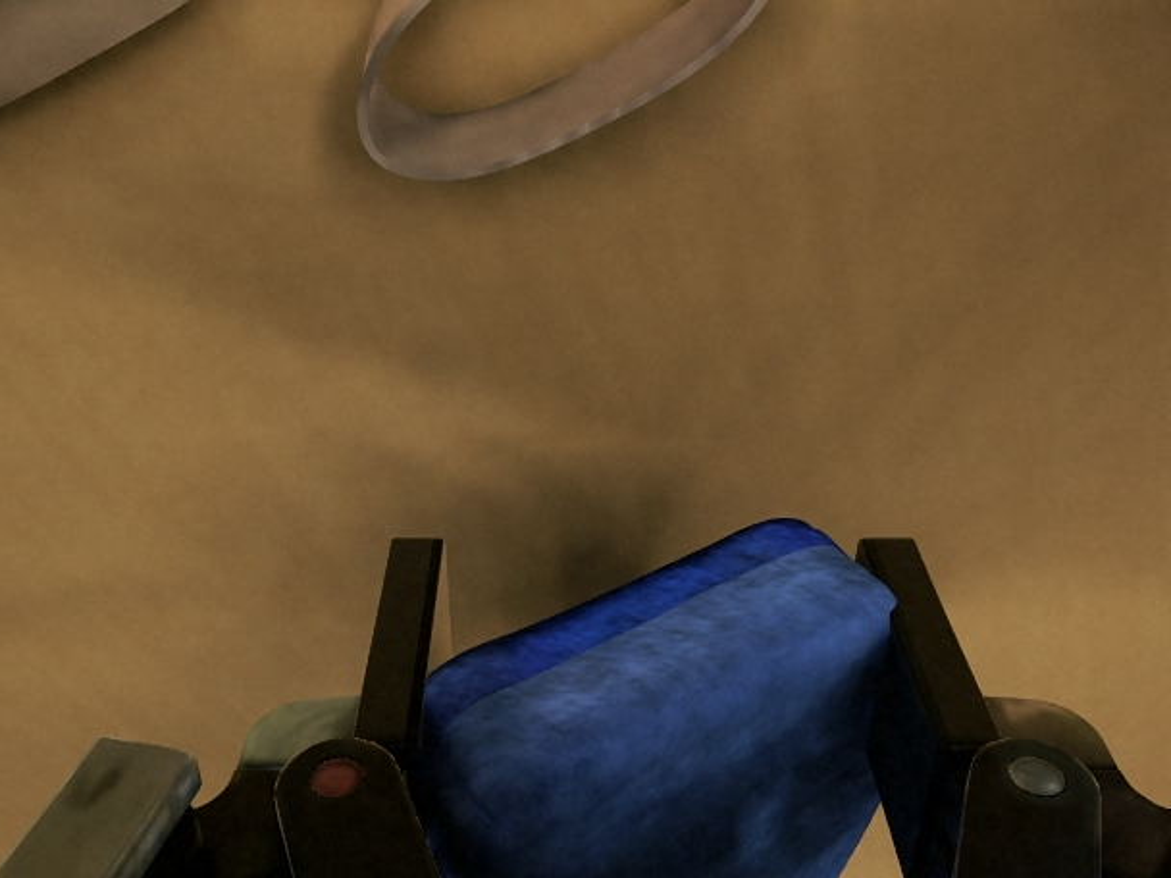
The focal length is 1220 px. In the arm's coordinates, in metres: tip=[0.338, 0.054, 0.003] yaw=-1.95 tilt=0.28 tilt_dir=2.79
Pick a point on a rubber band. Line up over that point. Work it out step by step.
Rubber band: pixel (530, 126)
Spot straight below the gripper: (635, 386)
Offset right in the image ≈ -0.016 m
Offset up in the image ≈ 0.051 m
Image right, in the arm's axes = (cos(yaw), sin(yaw)) = (cos(-1.95), sin(-1.95)) = (-0.370, -0.929)
Image up, in the arm's axes = (-sin(yaw), cos(yaw)) = (0.929, -0.370)
Move = offset right · image right + offset up · image up = -0.016 · (-0.370, -0.929) + 0.051 · (0.929, -0.370) = (0.053, -0.004) m
New position = tip + move = (0.338, 0.054) + (0.053, -0.004) = (0.391, 0.050) m
Distance to move = √(0.053² + (-0.004)²) = 0.053 m
Already lined up (within 0.02 m)? 0.053 ≥ 0.02, so no
